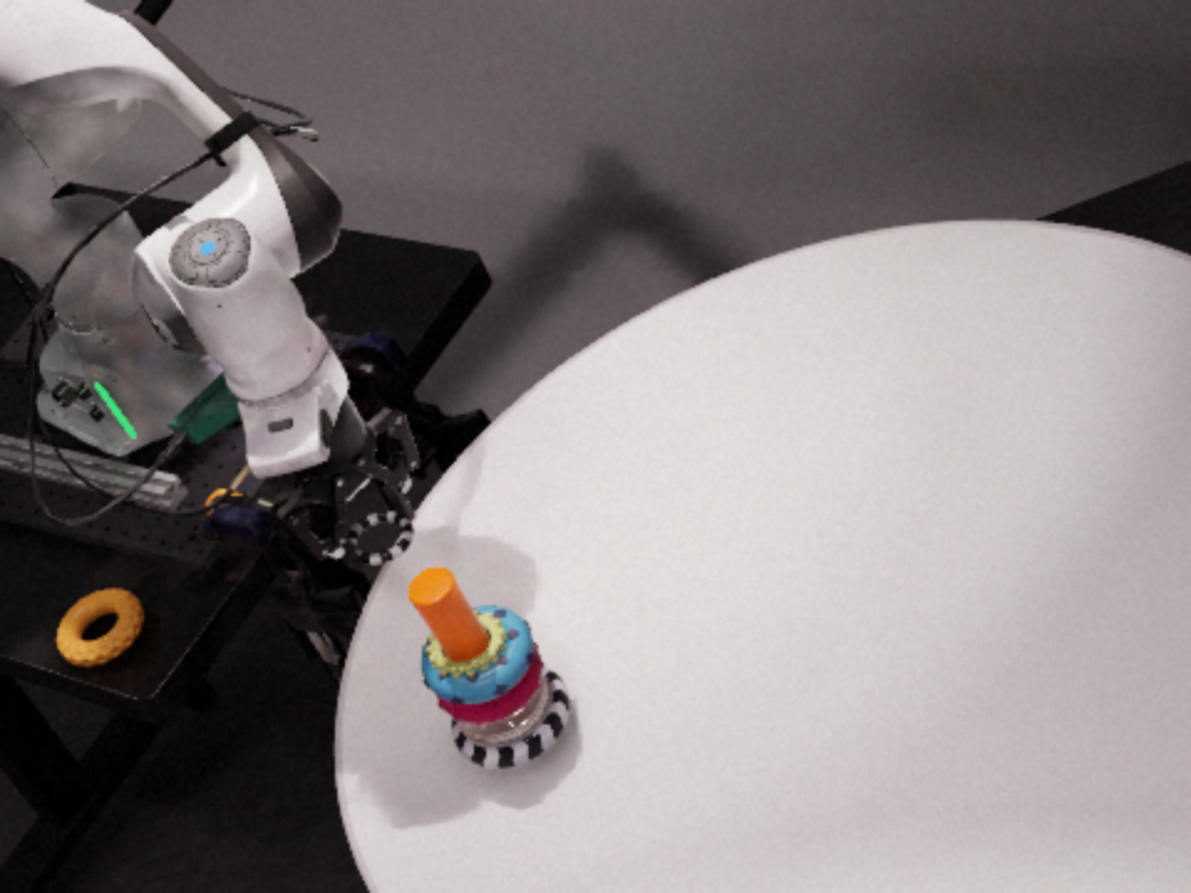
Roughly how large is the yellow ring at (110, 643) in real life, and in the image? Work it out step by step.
Actual span ≈ 8.6 cm
Edges: (59, 647), (141, 607)
Span in pixels = √((141 − 59)² + (647 − 607)²) = 91 px
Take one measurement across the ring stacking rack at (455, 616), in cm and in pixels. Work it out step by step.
Actual span ≈ 8.8 cm
Edges: (422, 570), (473, 659)
Span in pixels = √((473 − 422)² + (659 − 570)²) = 103 px
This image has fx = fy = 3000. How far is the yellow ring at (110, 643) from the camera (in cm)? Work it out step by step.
Distance = focal length × actual span / span in pixels = 3000 × 8.6 / 91 = 283.5 cm
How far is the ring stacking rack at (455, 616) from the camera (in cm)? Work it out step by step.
Distance = focal length × actual span / span in pixels = 3000 × 8.8 / 103 = 256.3 cm
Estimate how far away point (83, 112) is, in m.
2.761
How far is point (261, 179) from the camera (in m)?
2.441
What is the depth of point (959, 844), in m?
2.292
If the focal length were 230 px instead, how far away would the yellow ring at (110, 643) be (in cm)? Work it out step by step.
Distance = focal length × actual span / span in pixels = 230 × 8.6 / 91 = 21.7 cm
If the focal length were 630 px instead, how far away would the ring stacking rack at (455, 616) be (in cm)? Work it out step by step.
Distance = focal length × actual span / span in pixels = 630 × 8.8 / 103 = 53.8 cm
